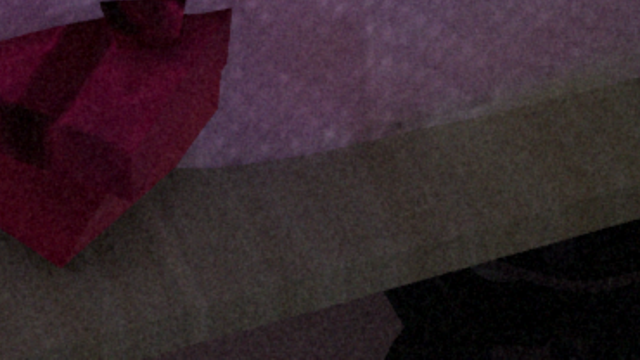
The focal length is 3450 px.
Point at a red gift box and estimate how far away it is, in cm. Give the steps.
Location: (49, 101)
Endpoints: (61, 26), (124, 212)
Span in pixels = sqrt((124 - 61)^2 + (212 - 26)^2) = 196 px
Physical span: about 9.5 cm
Depth = focal length * physical span / span in pixels = 3450 * 9.5 / 196 = 167.2 cm
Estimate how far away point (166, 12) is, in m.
1.569
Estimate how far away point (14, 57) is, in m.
1.567
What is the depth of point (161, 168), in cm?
161.4
